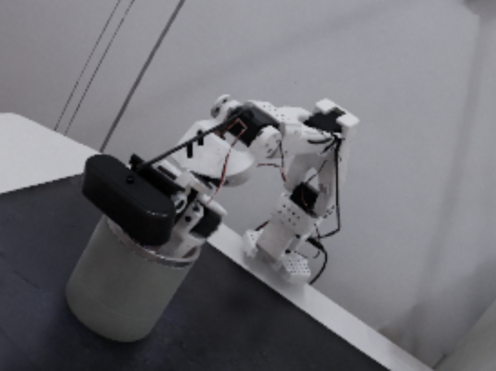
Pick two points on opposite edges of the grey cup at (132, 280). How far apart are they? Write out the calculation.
Real size ≈ 8.4 cm
Edges: (82, 254), (168, 300)
Size in pixels = √((168 - 82)² + (300 - 254)²) = 98 px
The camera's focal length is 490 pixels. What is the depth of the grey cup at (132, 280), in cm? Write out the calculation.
Distance = focal length · real size / size in pixels = 490 · 8.4 / 98 = 42.0 cm
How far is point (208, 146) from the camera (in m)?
0.404
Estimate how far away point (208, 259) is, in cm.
62.8
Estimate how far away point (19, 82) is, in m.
0.957
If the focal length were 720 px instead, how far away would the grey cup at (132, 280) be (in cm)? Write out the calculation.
Distance = focal length · real size / size in pixels = 720 · 8.4 / 98 = 61.7 cm
